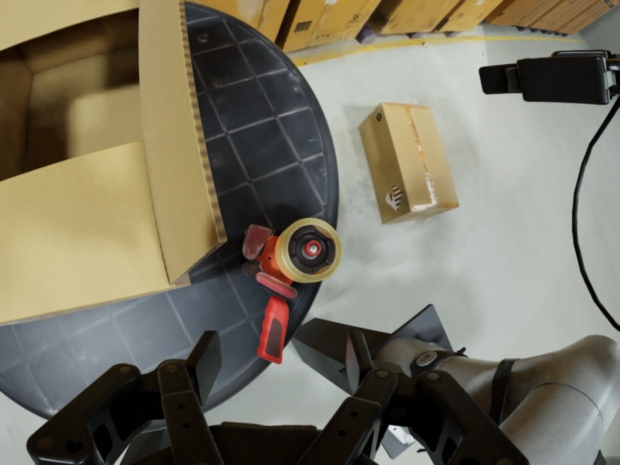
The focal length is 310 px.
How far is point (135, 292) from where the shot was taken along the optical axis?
0.24m

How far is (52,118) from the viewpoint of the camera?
42.0 cm

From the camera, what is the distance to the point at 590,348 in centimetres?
23.4

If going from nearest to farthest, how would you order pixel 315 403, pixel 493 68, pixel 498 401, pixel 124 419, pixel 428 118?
pixel 124 419 < pixel 493 68 < pixel 498 401 < pixel 315 403 < pixel 428 118

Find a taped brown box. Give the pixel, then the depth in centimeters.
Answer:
(405, 147), 123.5 centimeters

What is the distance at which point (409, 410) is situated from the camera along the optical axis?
0.10 meters

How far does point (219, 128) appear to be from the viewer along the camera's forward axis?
525 millimetres

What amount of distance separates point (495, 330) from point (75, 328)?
6.104ft

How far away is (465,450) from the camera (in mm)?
62

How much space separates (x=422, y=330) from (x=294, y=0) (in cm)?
114.5

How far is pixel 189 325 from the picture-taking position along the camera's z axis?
45.3cm

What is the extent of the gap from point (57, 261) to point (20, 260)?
0.05 meters

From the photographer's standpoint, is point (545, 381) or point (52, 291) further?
point (545, 381)

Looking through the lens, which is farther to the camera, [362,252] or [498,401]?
[362,252]

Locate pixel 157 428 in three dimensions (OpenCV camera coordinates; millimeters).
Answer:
(-256, 329, 411)

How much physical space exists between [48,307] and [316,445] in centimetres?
28.4

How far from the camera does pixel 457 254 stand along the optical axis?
1502mm

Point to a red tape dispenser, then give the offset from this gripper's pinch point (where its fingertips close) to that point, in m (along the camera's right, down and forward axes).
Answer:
[277, 316], offset (-0.034, 0.067, 0.295)

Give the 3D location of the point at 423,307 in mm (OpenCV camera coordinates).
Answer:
(534, 352, 1383)
